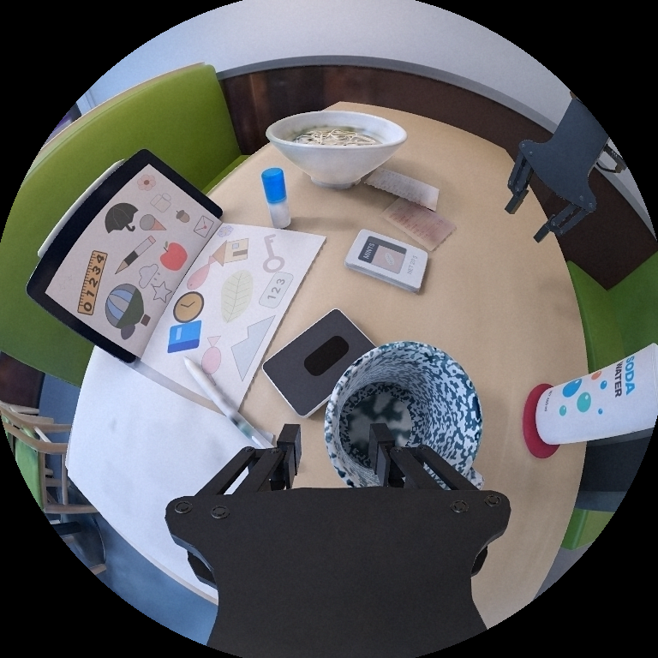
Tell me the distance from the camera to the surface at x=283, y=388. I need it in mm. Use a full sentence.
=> In camera coordinates, the surface at x=283, y=388 has a depth of 186 mm.
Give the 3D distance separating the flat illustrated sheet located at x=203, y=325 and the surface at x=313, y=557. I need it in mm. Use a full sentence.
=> distance from the flat illustrated sheet located at x=203, y=325 to the surface at x=313, y=557 is roughly 241 mm
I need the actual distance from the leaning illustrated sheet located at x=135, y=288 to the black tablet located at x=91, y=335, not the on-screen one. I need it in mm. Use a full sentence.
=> The actual distance between the leaning illustrated sheet located at x=135, y=288 and the black tablet located at x=91, y=335 is close to 79 mm.
